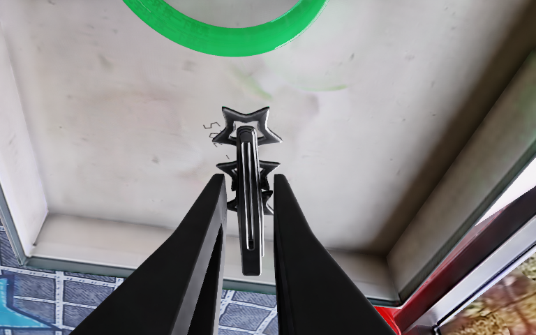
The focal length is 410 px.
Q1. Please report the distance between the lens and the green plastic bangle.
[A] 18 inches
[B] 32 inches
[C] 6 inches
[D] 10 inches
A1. [C]

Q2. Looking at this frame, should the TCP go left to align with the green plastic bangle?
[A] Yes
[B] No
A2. [A]

